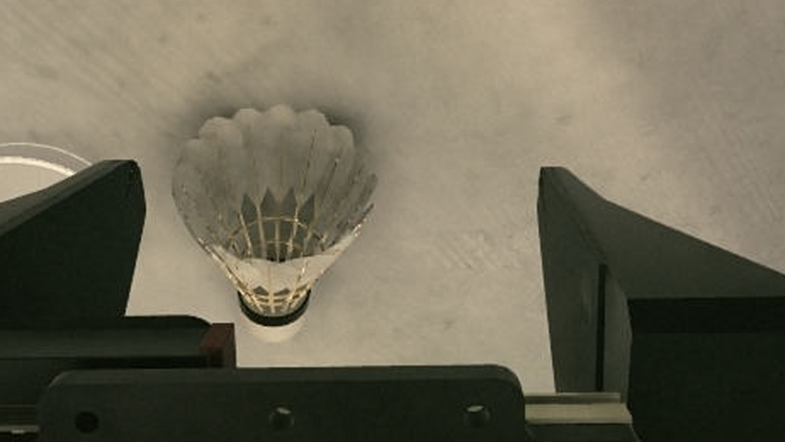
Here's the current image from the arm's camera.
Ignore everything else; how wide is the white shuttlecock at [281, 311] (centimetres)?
It's about 6 centimeters across.
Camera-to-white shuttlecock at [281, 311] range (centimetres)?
I'd say 31 centimeters.
